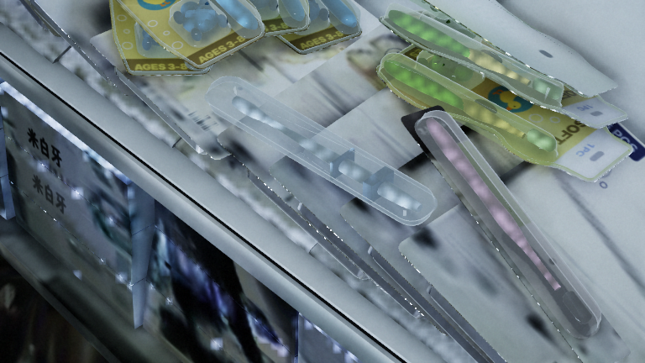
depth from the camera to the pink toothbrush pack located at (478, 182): 82.7 cm
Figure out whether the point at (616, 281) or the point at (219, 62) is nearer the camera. The point at (616, 281)
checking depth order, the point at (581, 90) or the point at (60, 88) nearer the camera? The point at (581, 90)
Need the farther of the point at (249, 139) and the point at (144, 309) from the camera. The point at (144, 309)
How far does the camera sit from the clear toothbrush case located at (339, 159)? 83.8 cm
